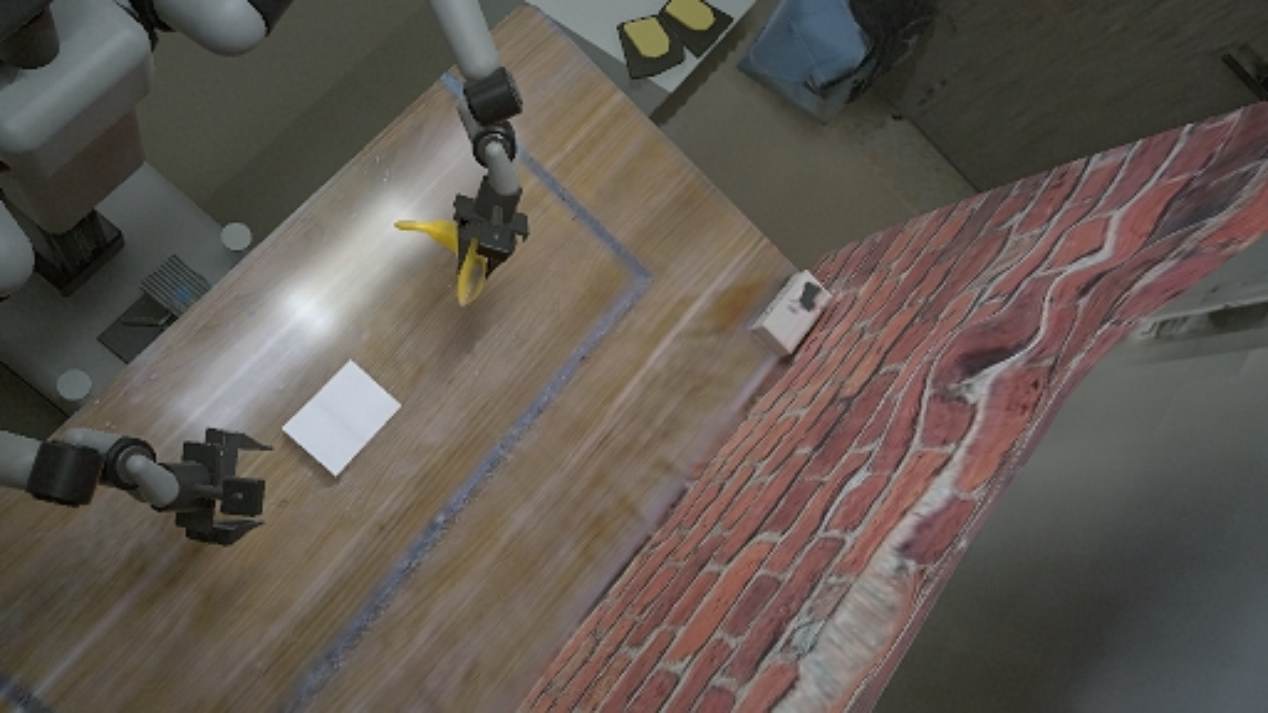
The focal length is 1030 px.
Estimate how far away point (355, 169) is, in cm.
158.4
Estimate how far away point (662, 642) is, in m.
1.290
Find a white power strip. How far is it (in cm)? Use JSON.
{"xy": [791, 303], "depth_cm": 176.9}
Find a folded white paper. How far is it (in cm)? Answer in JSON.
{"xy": [325, 424], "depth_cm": 149.0}
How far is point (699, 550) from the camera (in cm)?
142.3
